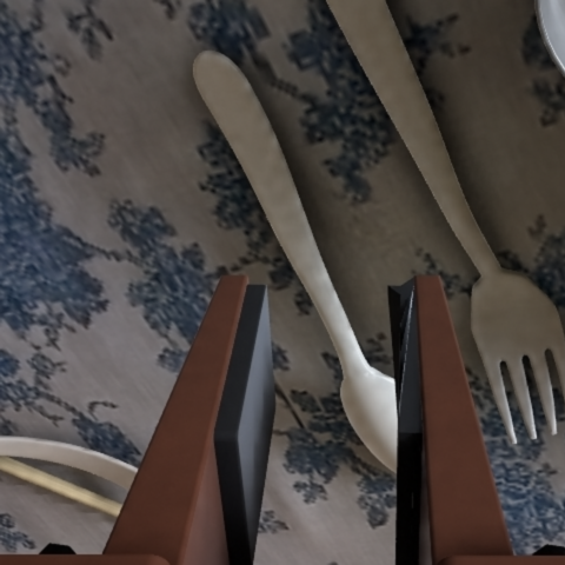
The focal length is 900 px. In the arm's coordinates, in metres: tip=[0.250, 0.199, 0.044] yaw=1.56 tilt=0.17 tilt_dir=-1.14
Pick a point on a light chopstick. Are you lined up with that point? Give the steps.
Light chopstick: at (92, 497)
Where the gripper would land: (405, 101)
Error right in the image ≈ -0.116 m
Error up in the image ≈ -0.172 m
Image right, in the arm's axes = (cos(yaw), sin(yaw)) = (cos(1.56), sin(1.56)) = (0.011, 1.000)
Image up, in the arm's axes = (-sin(yaw), cos(yaw)) = (-1.000, 0.011)
Move = error right * image right + error up * image up = -0.116 * (0.011, 1.000) + (-0.172) * (-1.000, 0.011) = (0.171, -0.118) m
Target = tip + move = (0.250, 0.199) + (0.171, -0.118) = (0.421, 0.081) m
Length of the move = sqrt(0.171^2 + (-0.118)^2) = 0.208 m
Lined up (within 0.02 m)? 0.208 >= 0.02, so no
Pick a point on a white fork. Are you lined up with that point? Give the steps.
White fork: at (367, 28)
Where the gripper would land: (405, 101)
Error right in the image ≈ -0.009 m
Error up in the image ≈ 0.018 m
Image right, in the arm's axes = (cos(yaw), sin(yaw)) = (cos(1.56), sin(1.56)) = (0.011, 1.000)
Image up, in the arm's axes = (-sin(yaw), cos(yaw)) = (-1.000, 0.011)
Move = error right * image right + error up * image up = -0.009 * (0.011, 1.000) + 0.018 * (-1.000, 0.011) = (-0.018, -0.009) m
Target = tip + move = (0.250, 0.199) + (-0.018, -0.009) = (0.232, 0.190) m
Length of the move = sqrt((-0.018)^2 + (-0.009)^2) = 0.02012 m
Lined up (within 0.02 m)? 0.02012 >= 0.02, so no
